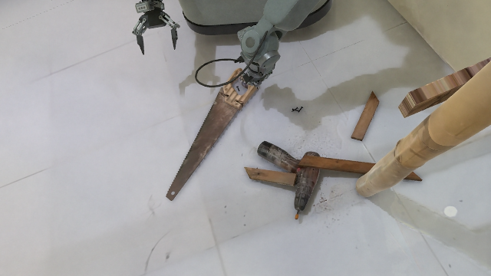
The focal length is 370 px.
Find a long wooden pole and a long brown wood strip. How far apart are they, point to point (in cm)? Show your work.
Long wooden pole: pixel (444, 123), depth ≈ 47.8 cm
Long brown wood strip: pixel (328, 162), depth ≈ 101.9 cm
Difference in the image plane ≈ 9.3 cm
Depth difference = 101.9 − 47.8 = 54.1 cm
Distance = √(difference in the image plane² + depth difference²) = √(9.3² + 54.1²) = 54.9 cm
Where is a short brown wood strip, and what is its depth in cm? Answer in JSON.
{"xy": [372, 103], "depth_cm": 113.8}
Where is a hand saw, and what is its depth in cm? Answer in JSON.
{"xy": [218, 111], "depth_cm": 125.5}
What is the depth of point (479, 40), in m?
0.991
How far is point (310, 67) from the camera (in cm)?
128.5
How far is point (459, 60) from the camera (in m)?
1.102
